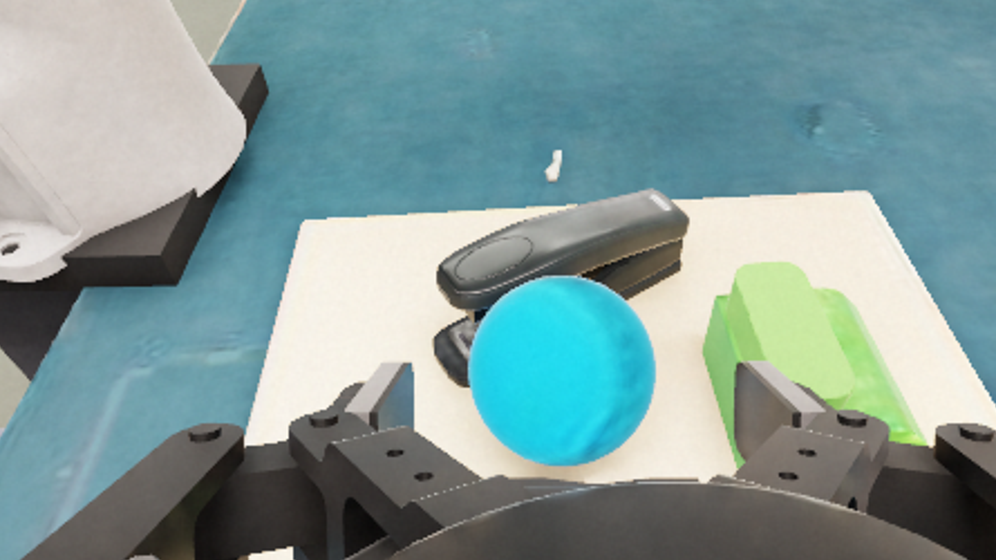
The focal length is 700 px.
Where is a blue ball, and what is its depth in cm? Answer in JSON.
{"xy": [553, 366], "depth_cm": 22.1}
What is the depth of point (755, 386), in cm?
15.3
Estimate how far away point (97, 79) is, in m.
0.308
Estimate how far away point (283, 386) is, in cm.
28.7
